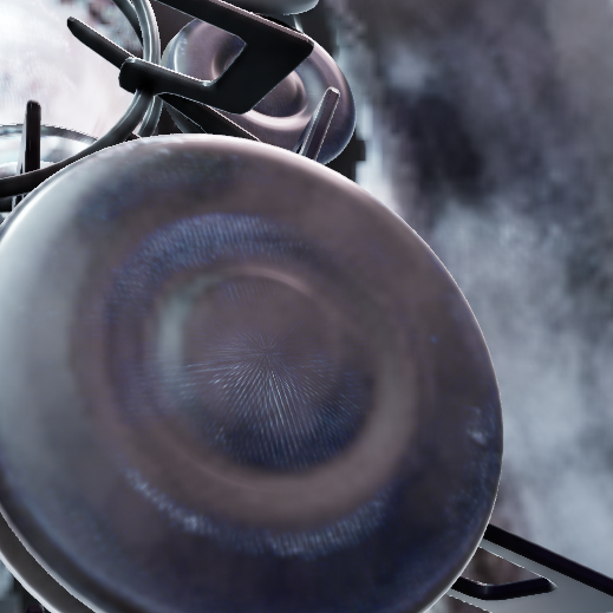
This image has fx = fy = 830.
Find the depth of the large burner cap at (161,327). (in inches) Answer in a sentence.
That's 6 in.

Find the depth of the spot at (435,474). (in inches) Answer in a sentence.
That's 6 in.

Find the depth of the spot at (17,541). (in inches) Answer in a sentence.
That's 5 in.

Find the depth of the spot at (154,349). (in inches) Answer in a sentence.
That's 5 in.

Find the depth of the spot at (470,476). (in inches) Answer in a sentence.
That's 6 in.

